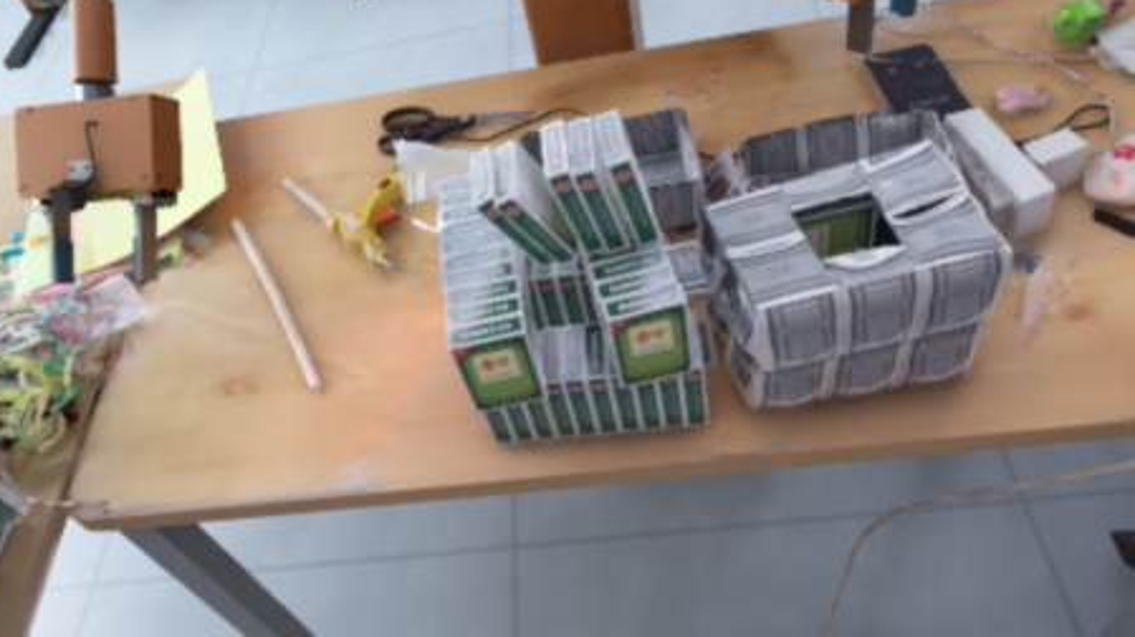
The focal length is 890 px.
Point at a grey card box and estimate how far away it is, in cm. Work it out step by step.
Position in the image: (931, 251)
Opposite edges: (718, 300), (987, 220)
Size in the image = √((987 − 718)² + (300 − 220)²) = 281 px
Real size ≈ 19.9 cm
Depth = focal length × real size / size in the image = 890 × 19.9 / 281 = 63.0 cm
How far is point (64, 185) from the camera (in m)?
0.821
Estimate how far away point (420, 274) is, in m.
0.987
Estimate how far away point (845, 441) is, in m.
0.745
